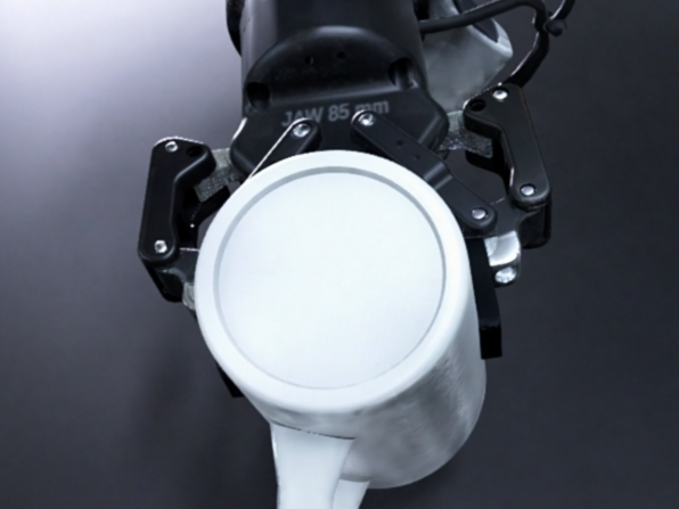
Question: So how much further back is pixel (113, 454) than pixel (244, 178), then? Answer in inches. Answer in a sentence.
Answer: Along the optical axis, pixel (113, 454) lies beyond pixel (244, 178) by 2.1 inches.

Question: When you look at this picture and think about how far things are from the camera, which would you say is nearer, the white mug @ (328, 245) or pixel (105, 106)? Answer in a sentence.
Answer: When the white mug @ (328, 245) and pixel (105, 106) are compared by distance to the camera, the closer is the white mug @ (328, 245).

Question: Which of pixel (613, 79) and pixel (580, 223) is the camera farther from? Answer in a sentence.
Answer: Looking at pixel (613, 79) and pixel (580, 223), the one further back is pixel (613, 79).

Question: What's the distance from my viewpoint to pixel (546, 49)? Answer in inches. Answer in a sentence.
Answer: In this image, the depth of pixel (546, 49) is roughly 15.8 inches.

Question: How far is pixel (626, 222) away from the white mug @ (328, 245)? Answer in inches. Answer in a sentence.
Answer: A string stretched from pixel (626, 222) to the white mug @ (328, 245) would measure 10.9 inches.

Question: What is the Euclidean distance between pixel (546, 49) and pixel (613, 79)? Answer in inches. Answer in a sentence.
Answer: Pixel (546, 49) and pixel (613, 79) are 7.3 inches apart.

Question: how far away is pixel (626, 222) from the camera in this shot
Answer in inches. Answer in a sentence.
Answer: Pixel (626, 222) has a depth from the camera of 17.7 inches.

